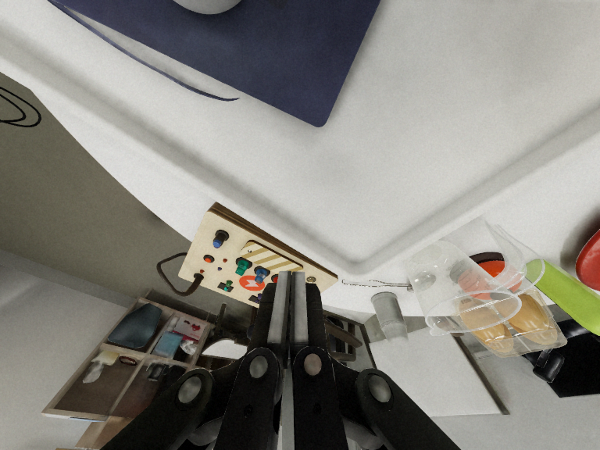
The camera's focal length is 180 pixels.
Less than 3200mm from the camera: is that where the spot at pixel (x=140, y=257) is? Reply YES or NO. YES
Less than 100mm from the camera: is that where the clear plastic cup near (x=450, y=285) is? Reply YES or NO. NO
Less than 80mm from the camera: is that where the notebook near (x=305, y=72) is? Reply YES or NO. NO
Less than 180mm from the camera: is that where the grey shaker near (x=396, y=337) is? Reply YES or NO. NO
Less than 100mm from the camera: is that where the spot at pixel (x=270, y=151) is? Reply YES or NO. NO
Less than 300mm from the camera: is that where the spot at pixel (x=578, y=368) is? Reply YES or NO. NO
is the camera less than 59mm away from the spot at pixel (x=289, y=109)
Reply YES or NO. NO
